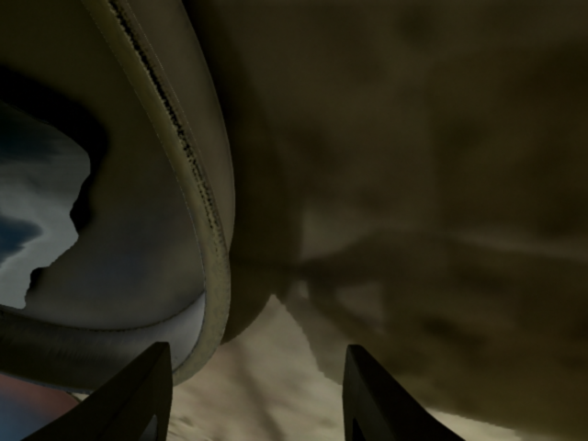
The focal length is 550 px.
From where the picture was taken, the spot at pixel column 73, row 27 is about 11.3 centimetres away.
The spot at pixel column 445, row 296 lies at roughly 13.9 centimetres from the camera.
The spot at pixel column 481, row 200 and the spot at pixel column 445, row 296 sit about 3.5 centimetres from each other.
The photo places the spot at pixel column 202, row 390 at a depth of 24.5 centimetres.
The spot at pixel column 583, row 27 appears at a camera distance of 8.2 centimetres.
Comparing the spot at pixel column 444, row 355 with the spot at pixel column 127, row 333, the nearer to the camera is the spot at pixel column 444, row 355.
